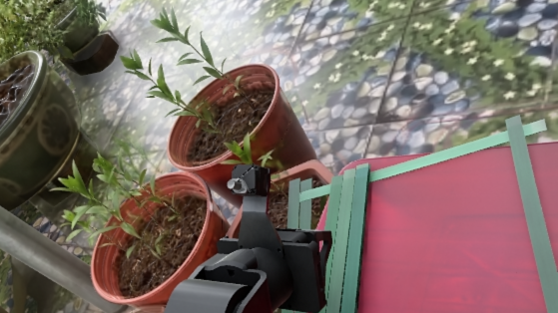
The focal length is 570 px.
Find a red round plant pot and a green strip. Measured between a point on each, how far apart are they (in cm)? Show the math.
Red round plant pot: at (168, 225), depth ≈ 141.3 cm
Green strip: at (351, 282), depth ≈ 61.4 cm
Difference across the image ≈ 30.6 cm
Depth difference = 141.3 − 61.4 = 79.9 cm
Straight-line distance = √(difference across the image² + depth difference²) = √(30.6² + 79.9²) = 85.6 cm
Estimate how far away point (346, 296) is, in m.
0.61
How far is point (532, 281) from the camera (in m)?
0.52
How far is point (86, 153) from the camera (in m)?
2.22
